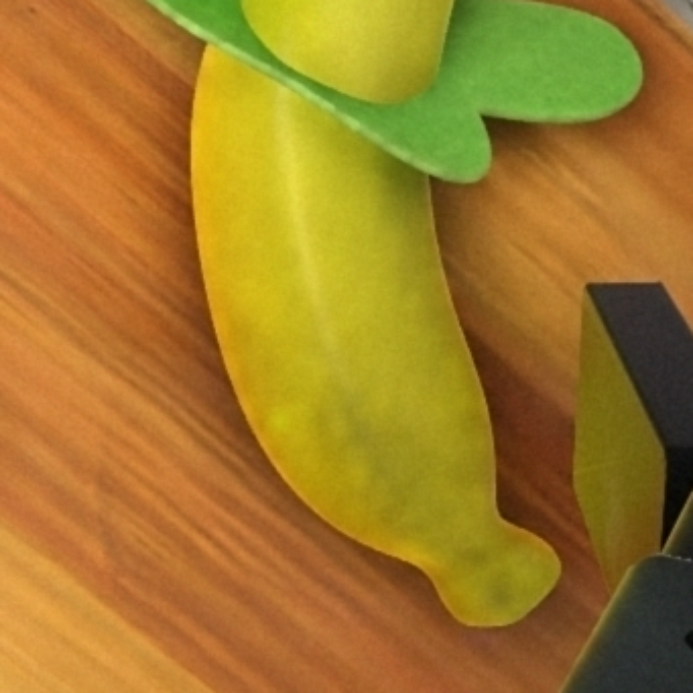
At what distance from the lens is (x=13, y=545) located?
0.208 metres

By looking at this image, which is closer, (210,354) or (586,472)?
(586,472)

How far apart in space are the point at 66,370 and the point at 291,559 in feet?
0.131

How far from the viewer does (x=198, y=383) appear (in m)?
0.209

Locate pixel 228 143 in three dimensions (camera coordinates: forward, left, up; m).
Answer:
(0.181, 0.014, 0.024)

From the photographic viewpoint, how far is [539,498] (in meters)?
0.218

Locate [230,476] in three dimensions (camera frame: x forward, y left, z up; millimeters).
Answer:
(211, 16, -17)

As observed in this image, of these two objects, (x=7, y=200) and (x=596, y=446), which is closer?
(x=596, y=446)

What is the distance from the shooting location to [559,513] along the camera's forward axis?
0.218 meters

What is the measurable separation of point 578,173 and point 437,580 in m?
0.058

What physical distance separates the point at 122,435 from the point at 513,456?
2.10 inches

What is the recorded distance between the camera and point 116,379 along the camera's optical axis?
8.14 inches

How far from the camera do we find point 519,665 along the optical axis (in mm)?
220

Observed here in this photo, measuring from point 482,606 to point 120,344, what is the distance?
0.058 meters

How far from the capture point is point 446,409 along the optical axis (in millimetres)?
185

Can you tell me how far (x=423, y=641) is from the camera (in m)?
0.218

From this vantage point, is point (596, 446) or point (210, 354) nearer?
point (596, 446)

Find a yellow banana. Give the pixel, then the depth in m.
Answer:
(326, 358), 0.179 m
